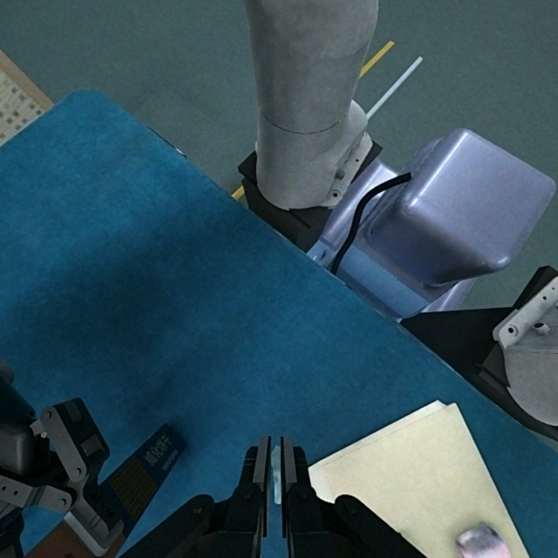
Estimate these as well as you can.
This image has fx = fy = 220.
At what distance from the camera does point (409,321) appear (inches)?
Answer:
Depth: 24.6 inches.
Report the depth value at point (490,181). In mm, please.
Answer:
Roughly 356 millimetres.
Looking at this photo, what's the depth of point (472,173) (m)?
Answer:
It's 0.359 metres away.
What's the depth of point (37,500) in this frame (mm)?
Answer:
The camera is 151 millimetres from point (37,500).
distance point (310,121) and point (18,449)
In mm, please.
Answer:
About 372 millimetres apart.
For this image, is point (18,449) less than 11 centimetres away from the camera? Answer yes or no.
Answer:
No
